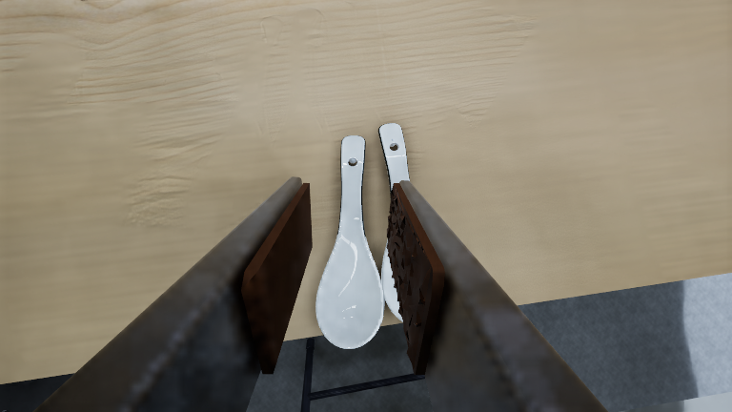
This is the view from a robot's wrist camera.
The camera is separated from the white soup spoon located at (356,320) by 16.5cm.
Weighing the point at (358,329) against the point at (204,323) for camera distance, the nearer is the point at (204,323).
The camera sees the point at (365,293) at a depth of 16.8cm.
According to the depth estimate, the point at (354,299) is 17.0cm from the camera.
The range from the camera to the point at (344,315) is 16.7cm.
